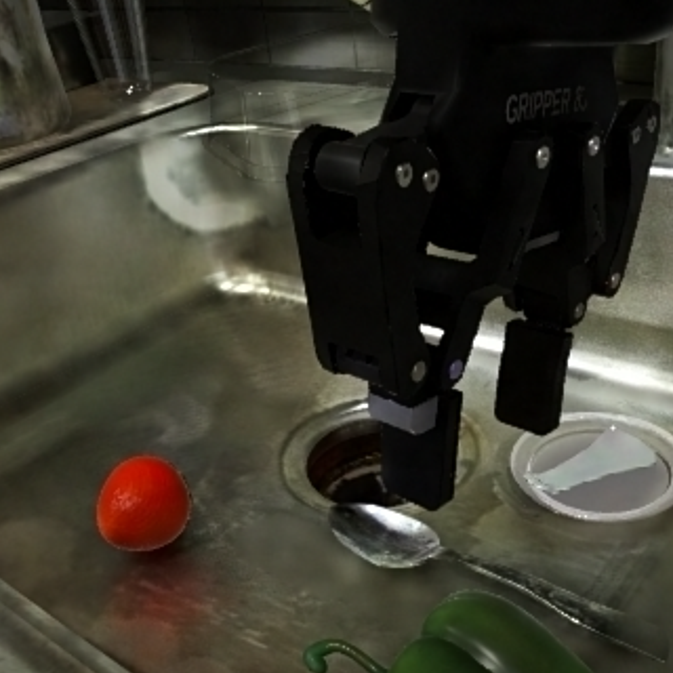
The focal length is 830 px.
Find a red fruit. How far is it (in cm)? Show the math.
Location: (146, 499)
Edges: (98, 503), (193, 503)
Size in pixels = 193 - 98 = 95 px
Real size ~ 4.5 cm
Distance from the camera = focal length * real size / size in pixels = 830 * 4.5 / 95 = 39.3 cm
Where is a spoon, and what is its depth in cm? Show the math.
Location: (362, 533)
Edges: (328, 517), (668, 639)
Size in pixels = sqrt((668 - 328)**2 + (639 - 517)**2) = 361 px
Real size ~ 16.4 cm
Distance from the camera = focal length * real size / size in pixels = 830 * 16.4 / 361 = 37.7 cm
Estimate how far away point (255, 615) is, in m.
0.37
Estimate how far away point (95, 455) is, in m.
0.49
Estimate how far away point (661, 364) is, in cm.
47.6
